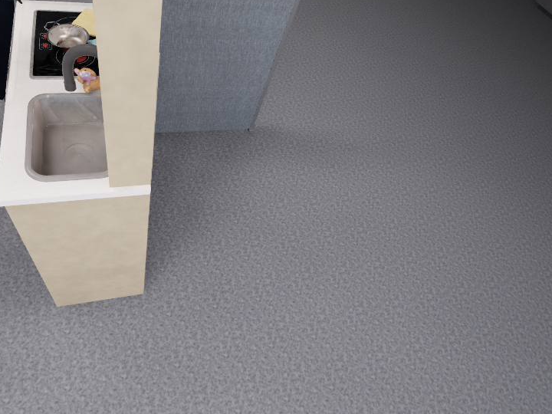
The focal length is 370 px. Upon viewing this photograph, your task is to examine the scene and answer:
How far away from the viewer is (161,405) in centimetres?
107.2

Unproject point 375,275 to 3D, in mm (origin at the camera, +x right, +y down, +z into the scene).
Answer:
(373, 268, 1570)

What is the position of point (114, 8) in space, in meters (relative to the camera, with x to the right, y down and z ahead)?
(-0.190, -0.234, 0.404)

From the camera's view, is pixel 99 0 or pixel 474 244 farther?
pixel 474 244

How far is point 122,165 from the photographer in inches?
25.18

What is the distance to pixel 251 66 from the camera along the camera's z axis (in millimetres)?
1470

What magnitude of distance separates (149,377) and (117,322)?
0.648ft

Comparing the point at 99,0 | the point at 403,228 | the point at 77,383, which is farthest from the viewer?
the point at 403,228

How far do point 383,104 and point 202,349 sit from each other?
5.545 ft

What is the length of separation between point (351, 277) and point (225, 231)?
51.8 cm

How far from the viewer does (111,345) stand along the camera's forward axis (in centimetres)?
110.5

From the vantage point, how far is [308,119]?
1.97 meters

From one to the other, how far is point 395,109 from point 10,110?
78.34 inches

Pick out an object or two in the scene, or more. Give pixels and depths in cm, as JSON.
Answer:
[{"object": "silver metal pan", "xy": [67, 34], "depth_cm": 85.7}]

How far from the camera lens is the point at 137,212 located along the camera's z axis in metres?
0.79

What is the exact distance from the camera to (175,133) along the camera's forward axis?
164.3cm

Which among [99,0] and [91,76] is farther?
[91,76]

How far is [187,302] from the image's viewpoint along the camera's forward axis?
1.26m
